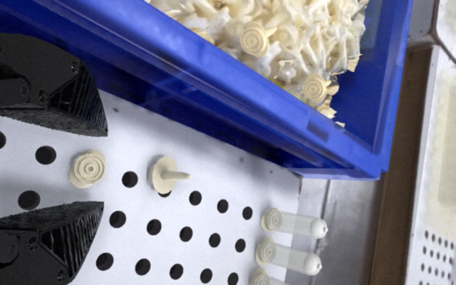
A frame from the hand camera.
Distance from the fingertips to the cream cap @ 253,43: 11.9cm.
Before approaching the capped tube @ 283,257, the arm must first move 10.4cm to the right and 6.2cm down.
Reaching the surface at 170,131 means the fingers travel 2.9cm to the right, 2.5cm up and 4.0cm forward.
For the fingers to line up with the surface at 262,107, the hand should shift 9.0cm to the right.
